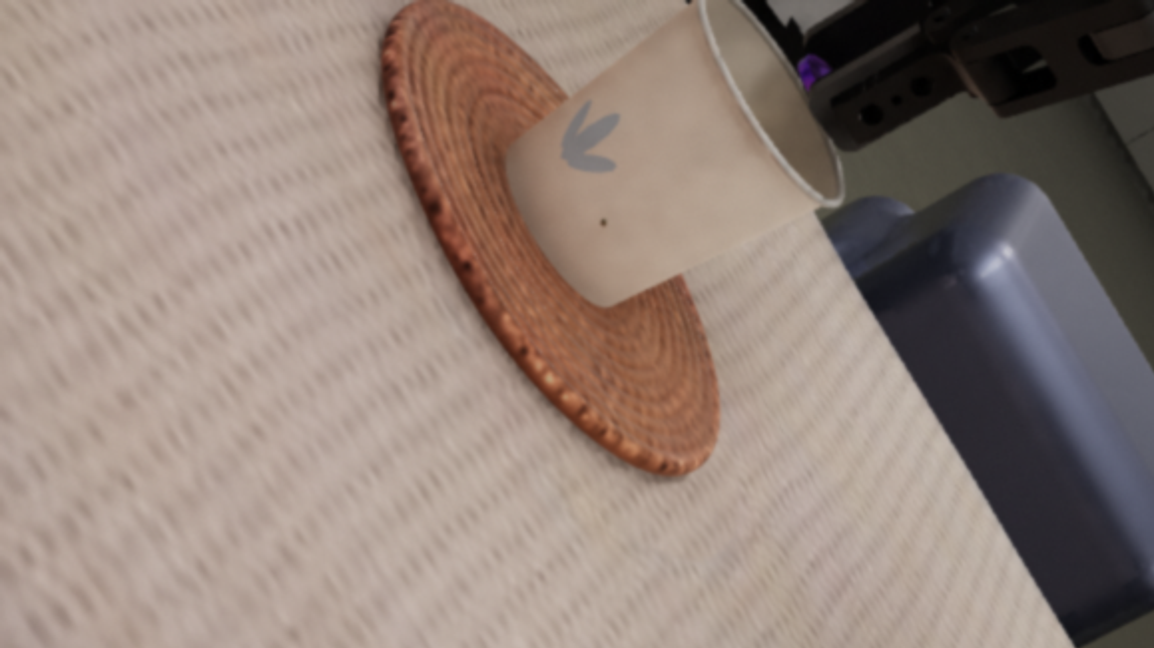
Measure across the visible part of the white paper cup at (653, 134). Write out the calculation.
Actual size ≈ 6.1 cm
Opposite edges: (616, 61), (716, 255)
Size in pixels = sqrt((716 - 616)^2 + (255 - 61)^2) = 218 px
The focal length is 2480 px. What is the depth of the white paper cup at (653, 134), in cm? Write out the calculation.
Distance from the camera = focal length * actual size / size in pixels = 2480 * 6.1 / 218 = 69.4 cm
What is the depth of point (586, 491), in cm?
65.8
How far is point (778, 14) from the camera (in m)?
1.031
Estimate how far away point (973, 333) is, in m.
1.152
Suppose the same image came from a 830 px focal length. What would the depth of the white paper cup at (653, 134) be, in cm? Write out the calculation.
Distance from the camera = focal length * actual size / size in pixels = 830 * 6.1 / 218 = 23.2 cm
